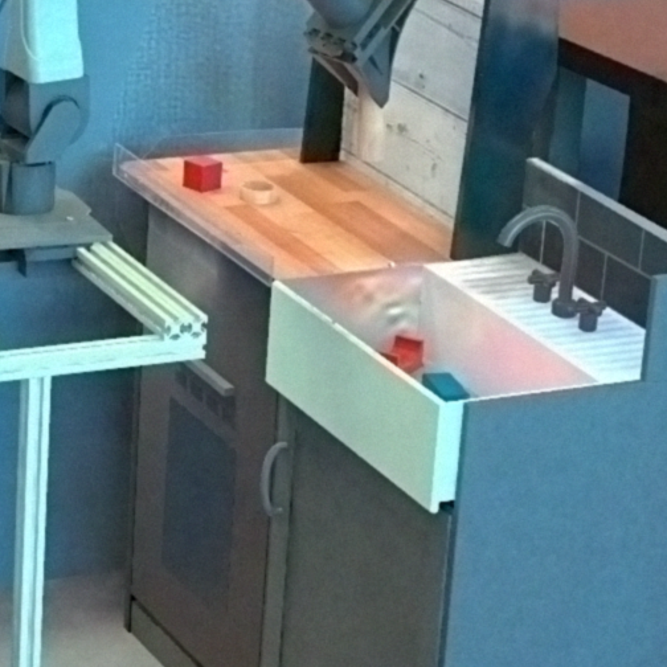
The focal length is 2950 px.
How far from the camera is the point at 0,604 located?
11.097 feet

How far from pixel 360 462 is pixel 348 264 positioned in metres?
0.243

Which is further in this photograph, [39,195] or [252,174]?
[252,174]

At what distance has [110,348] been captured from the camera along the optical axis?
2.542 meters

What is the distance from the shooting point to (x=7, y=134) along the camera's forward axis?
279.0 cm

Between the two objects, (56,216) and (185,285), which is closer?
(56,216)

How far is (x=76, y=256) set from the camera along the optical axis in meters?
2.724

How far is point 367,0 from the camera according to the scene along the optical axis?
2.903 meters

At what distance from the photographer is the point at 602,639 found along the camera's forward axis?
108.45 inches

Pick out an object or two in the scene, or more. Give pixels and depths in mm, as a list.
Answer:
- dark grey sink cabinet (379, 575): 2773 mm

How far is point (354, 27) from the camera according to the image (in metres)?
2.903

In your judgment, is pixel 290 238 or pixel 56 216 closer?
pixel 56 216

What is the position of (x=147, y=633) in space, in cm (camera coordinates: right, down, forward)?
(-20.8, 33.5, 329.1)

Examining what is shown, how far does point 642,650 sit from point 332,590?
0.308m

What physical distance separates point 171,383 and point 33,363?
651 millimetres

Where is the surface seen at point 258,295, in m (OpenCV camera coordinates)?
(-0.075, -0.038, 2.945)

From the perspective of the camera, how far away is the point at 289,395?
112.48 inches

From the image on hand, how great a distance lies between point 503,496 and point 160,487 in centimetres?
66.4
